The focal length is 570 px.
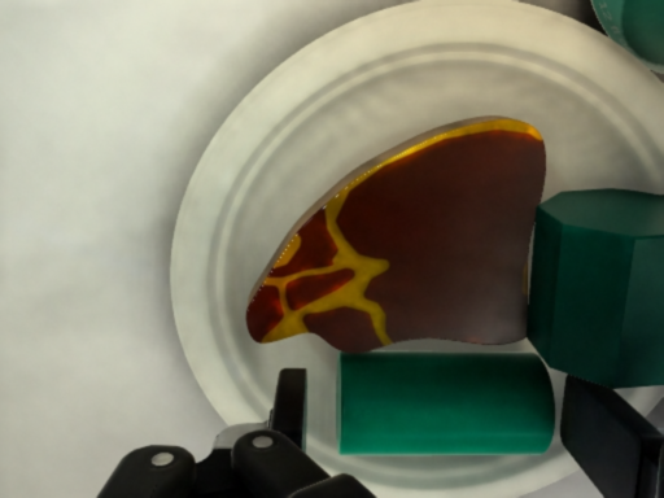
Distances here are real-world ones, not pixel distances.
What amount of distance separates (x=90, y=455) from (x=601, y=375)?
0.533 ft

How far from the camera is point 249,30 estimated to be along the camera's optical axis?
0.15 m

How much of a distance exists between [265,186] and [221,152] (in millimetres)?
17

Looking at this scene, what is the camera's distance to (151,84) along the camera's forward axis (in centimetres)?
15.6

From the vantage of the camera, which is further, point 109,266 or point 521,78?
point 109,266

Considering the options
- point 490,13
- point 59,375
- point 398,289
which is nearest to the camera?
point 490,13

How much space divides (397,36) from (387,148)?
32 mm

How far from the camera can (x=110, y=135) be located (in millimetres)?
160

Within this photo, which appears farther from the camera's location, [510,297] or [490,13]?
[510,297]

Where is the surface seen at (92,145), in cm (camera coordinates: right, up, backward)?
(-6.7, 2.9, -16.1)

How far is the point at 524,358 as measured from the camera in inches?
6.68

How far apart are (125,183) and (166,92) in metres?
0.03

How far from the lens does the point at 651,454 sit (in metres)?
0.12

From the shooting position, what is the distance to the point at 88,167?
0.16 metres

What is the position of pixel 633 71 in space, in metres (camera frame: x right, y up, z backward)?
(0.074, 0.043, -0.141)

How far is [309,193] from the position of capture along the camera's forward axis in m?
0.16

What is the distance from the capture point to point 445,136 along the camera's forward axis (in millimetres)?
147
